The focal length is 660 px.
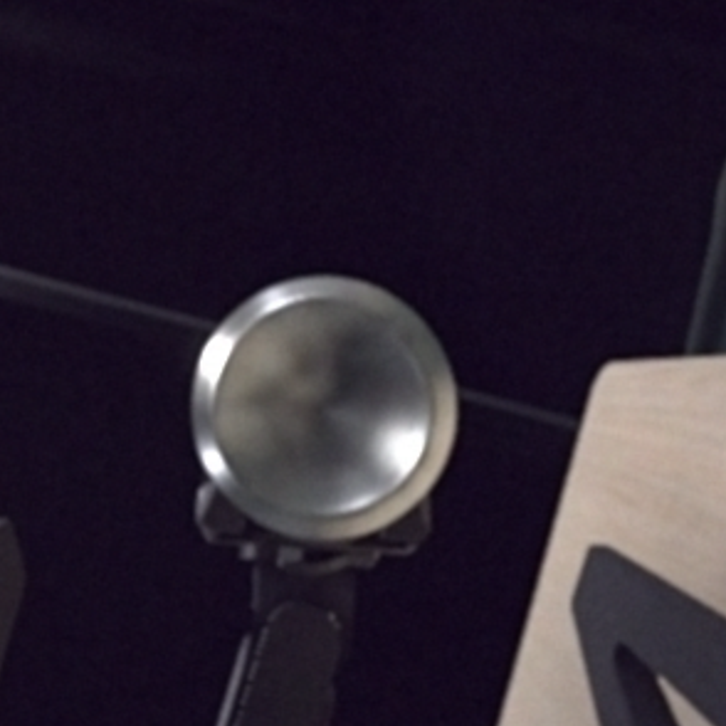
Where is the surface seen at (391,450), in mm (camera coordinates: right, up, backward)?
(5, -19, -139)

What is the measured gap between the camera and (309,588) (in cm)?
37.2

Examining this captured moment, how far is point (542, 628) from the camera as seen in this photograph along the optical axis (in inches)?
23.85

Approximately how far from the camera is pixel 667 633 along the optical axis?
86mm

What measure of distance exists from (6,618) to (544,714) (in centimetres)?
56.0

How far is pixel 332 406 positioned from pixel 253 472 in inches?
0.88

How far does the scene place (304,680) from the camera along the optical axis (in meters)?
0.361

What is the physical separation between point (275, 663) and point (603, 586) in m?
0.303

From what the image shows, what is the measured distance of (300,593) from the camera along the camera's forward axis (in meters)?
0.372

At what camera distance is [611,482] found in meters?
0.565

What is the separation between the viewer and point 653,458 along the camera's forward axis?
1.694ft

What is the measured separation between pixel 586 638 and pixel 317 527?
5.3 centimetres

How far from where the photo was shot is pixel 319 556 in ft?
1.097

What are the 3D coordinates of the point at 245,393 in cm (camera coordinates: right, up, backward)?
(-2.6, -0.7, -13.8)

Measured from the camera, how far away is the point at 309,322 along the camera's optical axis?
0.138 metres

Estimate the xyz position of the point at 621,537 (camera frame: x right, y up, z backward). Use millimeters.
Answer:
(190, -134, -526)
